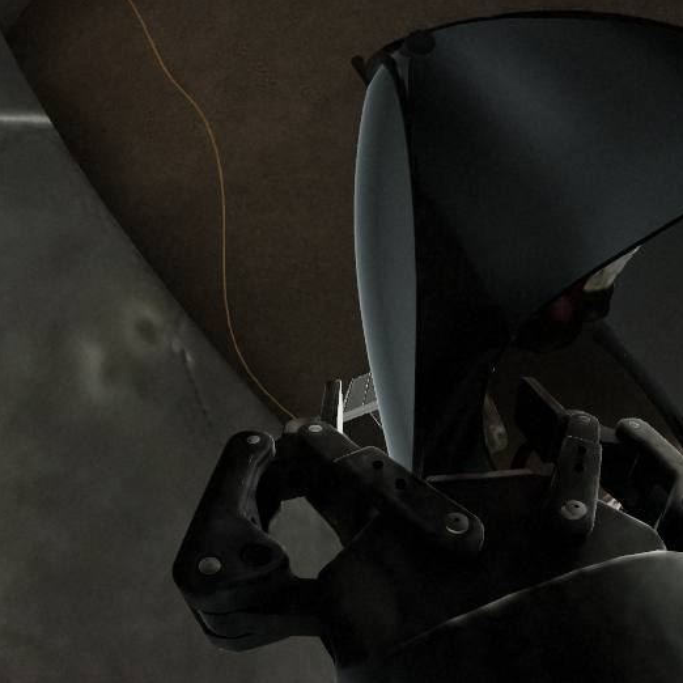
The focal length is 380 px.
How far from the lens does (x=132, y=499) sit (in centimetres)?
37.4

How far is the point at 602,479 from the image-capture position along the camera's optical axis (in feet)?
0.347

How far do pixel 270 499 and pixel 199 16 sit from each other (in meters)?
0.777

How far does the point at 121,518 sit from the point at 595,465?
1.450 ft

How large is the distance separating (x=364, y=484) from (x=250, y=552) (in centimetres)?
3.0

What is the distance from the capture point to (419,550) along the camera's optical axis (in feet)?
0.224

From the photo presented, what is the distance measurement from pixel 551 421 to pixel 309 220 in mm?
637

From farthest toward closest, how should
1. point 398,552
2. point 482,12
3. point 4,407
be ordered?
point 482,12 > point 4,407 > point 398,552

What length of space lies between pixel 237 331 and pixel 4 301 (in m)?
0.551

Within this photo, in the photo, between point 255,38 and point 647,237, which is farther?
point 255,38

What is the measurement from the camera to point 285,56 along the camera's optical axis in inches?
20.57

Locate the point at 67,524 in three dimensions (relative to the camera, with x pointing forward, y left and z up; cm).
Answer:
(27.9, 27.8, -17.1)

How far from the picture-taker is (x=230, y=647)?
63mm

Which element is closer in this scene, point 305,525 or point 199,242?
point 305,525

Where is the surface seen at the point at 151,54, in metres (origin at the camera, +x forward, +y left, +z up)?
(0.521, 0.371, 0.551)

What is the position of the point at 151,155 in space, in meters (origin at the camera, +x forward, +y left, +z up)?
(0.638, 0.384, 0.376)

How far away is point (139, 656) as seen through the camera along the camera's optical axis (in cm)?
24.8

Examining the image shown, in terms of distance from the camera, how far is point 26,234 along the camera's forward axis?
383mm

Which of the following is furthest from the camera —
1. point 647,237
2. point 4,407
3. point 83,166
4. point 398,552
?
point 83,166

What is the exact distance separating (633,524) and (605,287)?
19.42 inches

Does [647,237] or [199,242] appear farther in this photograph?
[199,242]

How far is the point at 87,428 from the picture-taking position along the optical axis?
36.6 centimetres

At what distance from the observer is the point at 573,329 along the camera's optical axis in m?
0.401
